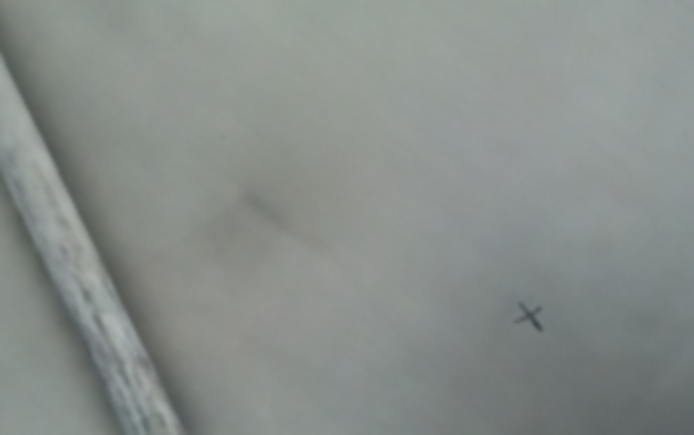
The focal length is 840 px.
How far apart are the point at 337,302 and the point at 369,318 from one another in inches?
0.41

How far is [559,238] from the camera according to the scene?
246mm

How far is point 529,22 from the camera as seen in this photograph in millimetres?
253

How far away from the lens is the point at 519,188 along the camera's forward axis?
24.8cm

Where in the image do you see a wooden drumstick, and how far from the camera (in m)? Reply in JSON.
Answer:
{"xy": [25, 182], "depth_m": 0.241}

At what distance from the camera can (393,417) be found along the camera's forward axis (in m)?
0.24

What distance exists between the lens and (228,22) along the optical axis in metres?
0.26

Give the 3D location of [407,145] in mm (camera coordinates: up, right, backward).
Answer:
(22, 18, -251)

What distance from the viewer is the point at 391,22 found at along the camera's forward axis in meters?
0.26

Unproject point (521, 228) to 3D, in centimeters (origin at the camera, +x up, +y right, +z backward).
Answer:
(-0.3, 5.1, -24.6)

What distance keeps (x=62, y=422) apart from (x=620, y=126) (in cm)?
18.5

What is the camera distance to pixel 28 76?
26.0cm

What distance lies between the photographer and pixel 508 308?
24.4 centimetres
